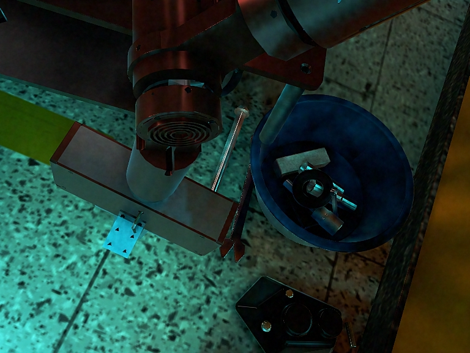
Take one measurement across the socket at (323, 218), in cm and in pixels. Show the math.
Physical size: about 2.5 cm
Edges: (319, 224), (330, 210)
Apparent size = sqrt((330 - 319)^2 + (224 - 210)^2) = 18 px
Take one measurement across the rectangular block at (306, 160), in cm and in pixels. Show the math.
Physical size: about 9.2 cm
Edges: (273, 169), (327, 155)
Apparent size = sqrt((327 - 273)^2 + (169 - 155)^2) = 56 px
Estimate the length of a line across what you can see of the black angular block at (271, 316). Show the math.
Physical size: about 13.3 cm
Edges: (237, 301), (334, 345)
Apparent size = sqrt((334 - 237)^2 + (345 - 301)^2) = 107 px
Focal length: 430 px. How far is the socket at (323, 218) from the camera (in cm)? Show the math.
Distance from the camera = focal length * physical size / apparent size = 430 * 2.5 / 18 = 59.7 cm
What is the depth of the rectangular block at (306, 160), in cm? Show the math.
Distance from the camera = focal length * physical size / apparent size = 430 * 9.2 / 56 = 70.6 cm
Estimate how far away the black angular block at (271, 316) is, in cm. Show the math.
Distance from the camera = focal length * physical size / apparent size = 430 * 13.3 / 107 = 53.4 cm
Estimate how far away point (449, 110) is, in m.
0.75
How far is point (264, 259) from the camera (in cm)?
61.1
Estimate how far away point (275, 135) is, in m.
0.52
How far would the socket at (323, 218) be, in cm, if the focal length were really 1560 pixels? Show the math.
Distance from the camera = focal length * physical size / apparent size = 1560 * 2.5 / 18 = 216.7 cm
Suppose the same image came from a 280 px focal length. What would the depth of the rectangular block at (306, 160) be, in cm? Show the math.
Distance from the camera = focal length * physical size / apparent size = 280 * 9.2 / 56 = 46.0 cm
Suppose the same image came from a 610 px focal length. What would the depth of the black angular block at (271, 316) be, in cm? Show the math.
Distance from the camera = focal length * physical size / apparent size = 610 * 13.3 / 107 = 75.8 cm
